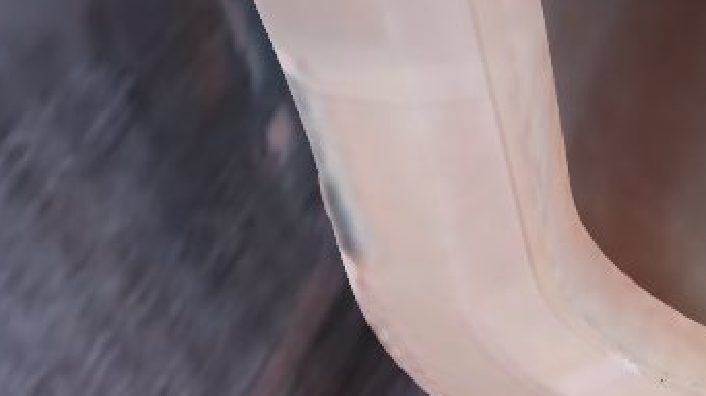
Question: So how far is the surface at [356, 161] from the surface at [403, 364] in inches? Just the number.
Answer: 1.5

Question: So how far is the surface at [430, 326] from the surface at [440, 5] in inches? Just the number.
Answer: 2.1

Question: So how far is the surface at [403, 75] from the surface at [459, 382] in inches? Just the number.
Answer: 2.2

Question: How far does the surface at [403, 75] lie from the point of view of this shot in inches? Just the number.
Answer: 5.5

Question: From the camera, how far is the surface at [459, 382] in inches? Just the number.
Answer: 7.3

